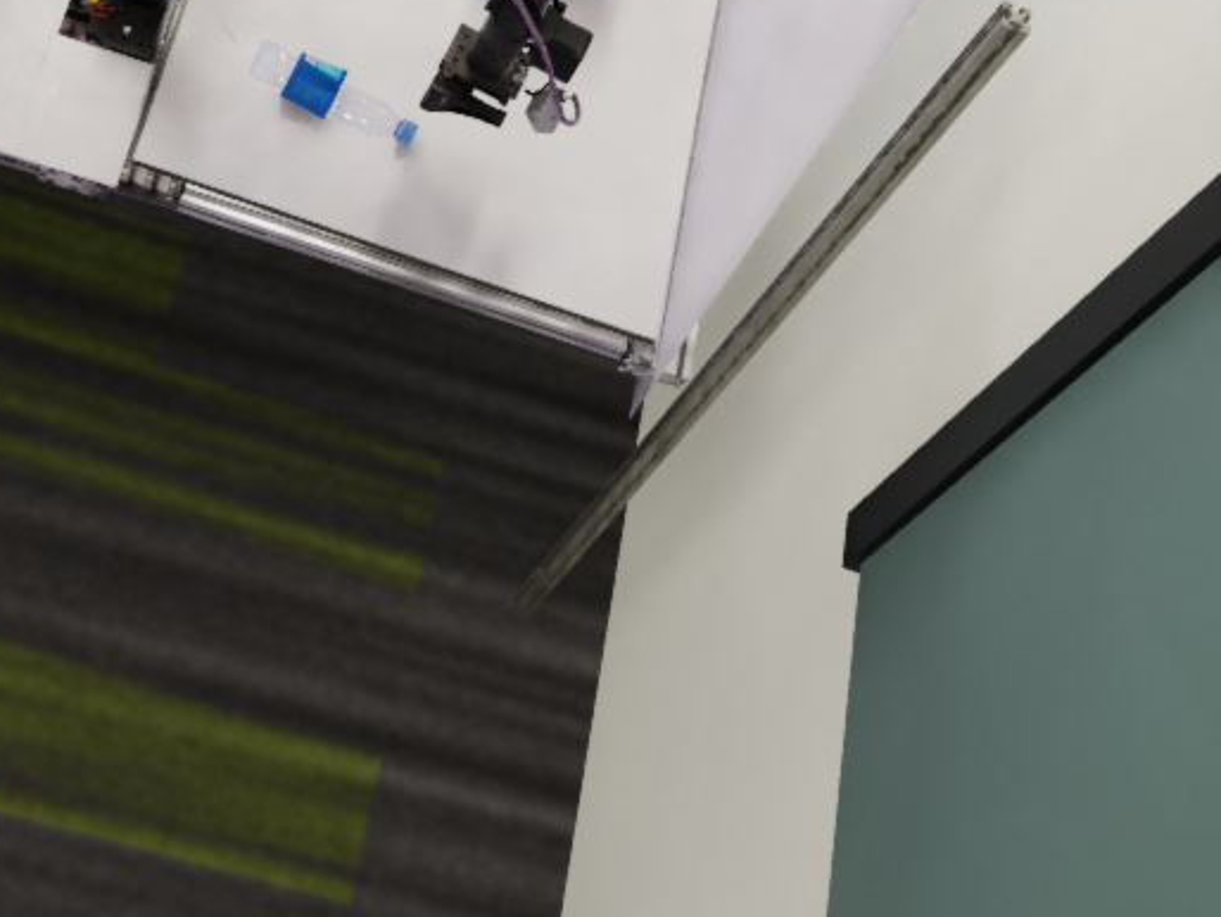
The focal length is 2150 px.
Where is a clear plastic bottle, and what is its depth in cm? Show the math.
Location: (314, 77)
Edges: (254, 61), (408, 125)
Size in pixels = √((408 - 254)² + (125 - 61)²) = 167 px
Actual size ≈ 21.6 cm
Depth = focal length · actual size / size in pixels = 2150 · 21.6 / 167 = 278.1 cm
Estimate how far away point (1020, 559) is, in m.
1.978
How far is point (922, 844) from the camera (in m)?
1.999
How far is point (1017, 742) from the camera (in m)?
1.873
